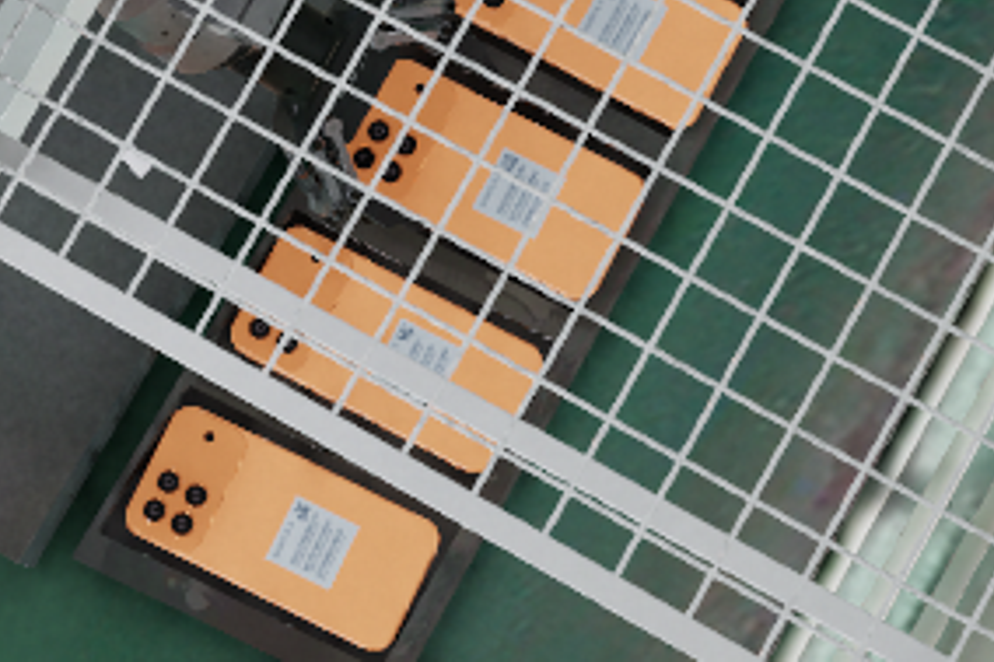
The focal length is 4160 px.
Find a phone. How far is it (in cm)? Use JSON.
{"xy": [271, 516], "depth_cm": 226.4}
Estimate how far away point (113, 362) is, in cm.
227.9
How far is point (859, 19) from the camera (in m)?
2.31
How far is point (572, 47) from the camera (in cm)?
229.8
